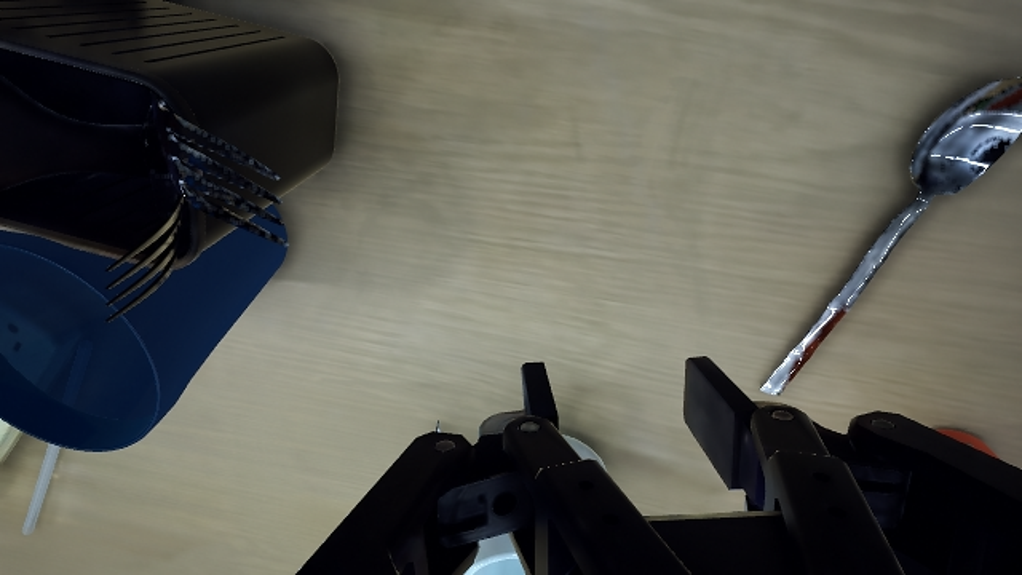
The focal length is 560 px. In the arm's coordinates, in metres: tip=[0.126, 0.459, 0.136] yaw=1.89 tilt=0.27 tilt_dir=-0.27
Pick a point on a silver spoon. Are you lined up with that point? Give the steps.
Silver spoon: at (958, 128)
Spot straight below the gripper: (605, 239)
Gap right in the picture ≈ 0.140 m
Gap up in the picture ≈ 0.053 m
Picture right, in the arm's axes = (cos(yaw), sin(yaw)) = (cos(1.89), sin(1.89)) = (-0.314, 0.949)
Picture up, in the arm's axes = (-sin(yaw), cos(yaw)) = (-0.949, -0.314)
Move = gap right × picture right + gap up × picture up = 0.140 × (-0.314, 0.949) + 0.053 × (-0.949, -0.314) = (-0.094, 0.116) m
Goal = tip + move = (0.126, 0.459) + (-0.094, 0.116) = (0.032, 0.575) m
Length of the move = √((-0.094)² + 0.116²) = 0.149 m
Lined up (within 0.02 m)? 0.149 ≥ 0.02, so no
